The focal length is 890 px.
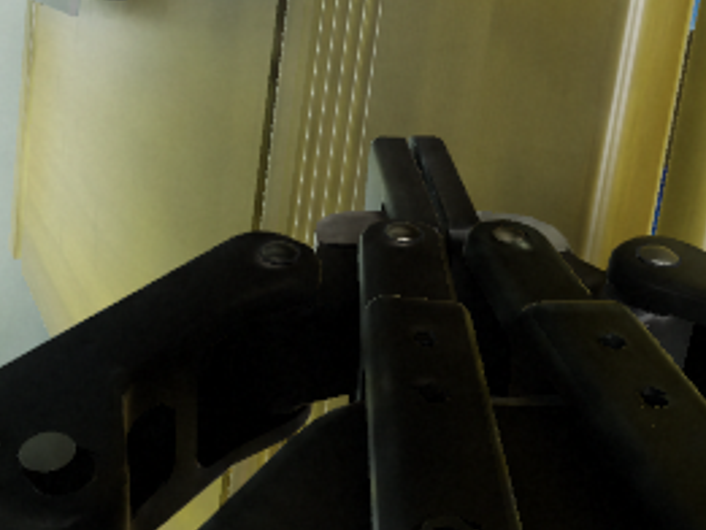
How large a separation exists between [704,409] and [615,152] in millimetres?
80

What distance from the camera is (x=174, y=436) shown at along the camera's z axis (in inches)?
4.26

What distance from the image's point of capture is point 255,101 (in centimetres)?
29.8

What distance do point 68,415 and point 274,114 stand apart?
20.3 cm

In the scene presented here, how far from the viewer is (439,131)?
0.671ft

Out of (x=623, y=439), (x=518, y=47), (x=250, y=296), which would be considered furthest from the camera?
(x=518, y=47)

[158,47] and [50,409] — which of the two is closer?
[50,409]

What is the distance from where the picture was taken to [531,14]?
176 mm

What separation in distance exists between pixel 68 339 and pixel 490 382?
0.06 metres

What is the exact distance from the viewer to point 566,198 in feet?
0.56

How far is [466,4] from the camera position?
0.634ft

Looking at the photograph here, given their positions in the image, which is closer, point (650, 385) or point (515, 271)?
point (650, 385)

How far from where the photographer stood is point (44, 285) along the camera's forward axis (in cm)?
62.5

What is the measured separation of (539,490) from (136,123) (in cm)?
36.6

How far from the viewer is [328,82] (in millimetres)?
249

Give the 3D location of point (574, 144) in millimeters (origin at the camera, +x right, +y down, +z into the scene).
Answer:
(40, -23, 169)

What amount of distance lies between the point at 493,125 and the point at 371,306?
9.5cm

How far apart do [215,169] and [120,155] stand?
0.449ft

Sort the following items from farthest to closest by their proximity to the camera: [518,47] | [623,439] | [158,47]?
[158,47]
[518,47]
[623,439]

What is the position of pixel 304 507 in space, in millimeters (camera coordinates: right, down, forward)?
(-5, 21, 85)

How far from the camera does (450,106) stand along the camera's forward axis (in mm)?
201

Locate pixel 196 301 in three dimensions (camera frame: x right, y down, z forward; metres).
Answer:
(-0.019, 0.004, 0.108)

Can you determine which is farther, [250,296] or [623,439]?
[250,296]
